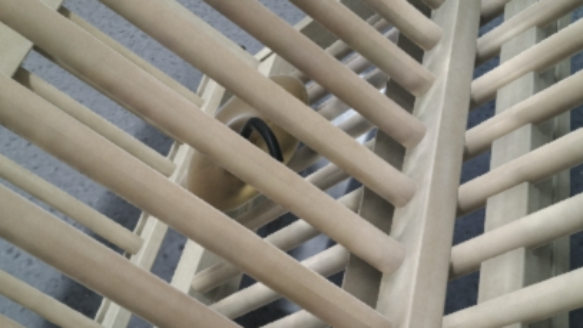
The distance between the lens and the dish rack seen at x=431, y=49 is 266 mm.
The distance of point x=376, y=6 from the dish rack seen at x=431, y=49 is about 23 mm.
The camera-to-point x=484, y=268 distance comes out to 200 mm.
